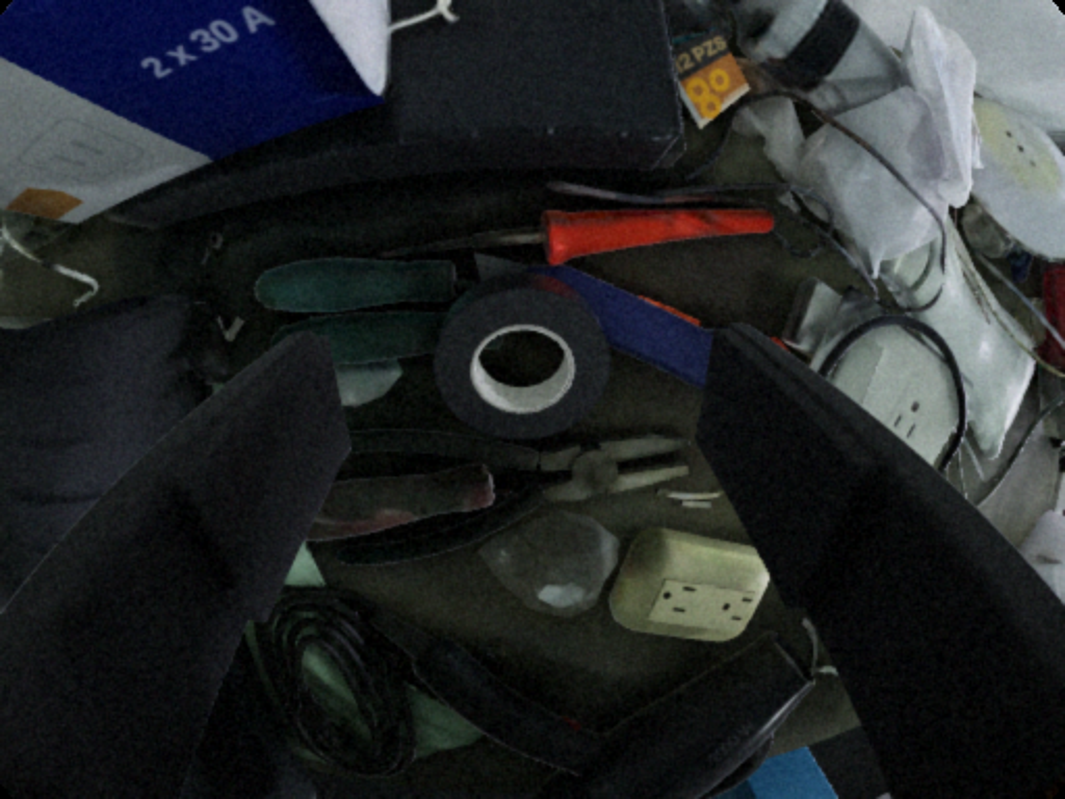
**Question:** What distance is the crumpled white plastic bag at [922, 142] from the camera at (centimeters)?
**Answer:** 14.9 centimeters, roughly.

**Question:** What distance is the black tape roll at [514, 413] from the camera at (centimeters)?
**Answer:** 21.7 centimeters, roughly.

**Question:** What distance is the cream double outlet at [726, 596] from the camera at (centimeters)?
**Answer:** 22.7 centimeters, roughly.

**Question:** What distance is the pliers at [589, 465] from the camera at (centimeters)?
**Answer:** 23.5 centimeters, roughly.

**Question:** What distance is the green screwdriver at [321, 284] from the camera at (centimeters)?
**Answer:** 20.3 centimeters, roughly.

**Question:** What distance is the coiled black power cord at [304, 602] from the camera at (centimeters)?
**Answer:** 23.5 centimeters, roughly.

